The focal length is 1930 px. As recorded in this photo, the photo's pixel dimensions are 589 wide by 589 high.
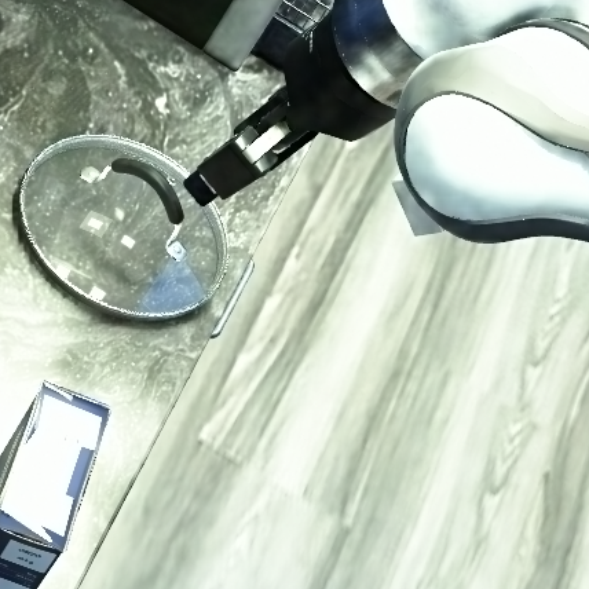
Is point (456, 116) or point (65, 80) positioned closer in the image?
point (456, 116)

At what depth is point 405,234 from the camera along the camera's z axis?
9.513 feet

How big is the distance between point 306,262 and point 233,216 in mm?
1259

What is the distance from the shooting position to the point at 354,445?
8.582 feet

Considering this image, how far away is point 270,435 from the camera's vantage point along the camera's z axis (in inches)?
100.81

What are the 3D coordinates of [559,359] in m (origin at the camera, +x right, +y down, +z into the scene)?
(0.398, 0.098, 2.893)

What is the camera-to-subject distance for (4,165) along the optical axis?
1.441 metres

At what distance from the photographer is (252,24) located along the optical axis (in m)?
1.568

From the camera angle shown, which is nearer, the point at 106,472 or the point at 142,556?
the point at 106,472

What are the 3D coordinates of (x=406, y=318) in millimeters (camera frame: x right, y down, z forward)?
(163, 35, 2799)

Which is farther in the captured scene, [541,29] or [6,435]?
[6,435]

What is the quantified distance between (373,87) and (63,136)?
0.446m

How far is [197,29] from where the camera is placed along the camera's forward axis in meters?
1.590

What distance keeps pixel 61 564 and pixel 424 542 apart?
4.446 feet

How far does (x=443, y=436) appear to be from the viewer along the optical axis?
2698 mm

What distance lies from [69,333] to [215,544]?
3.553 feet

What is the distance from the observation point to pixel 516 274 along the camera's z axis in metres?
2.960
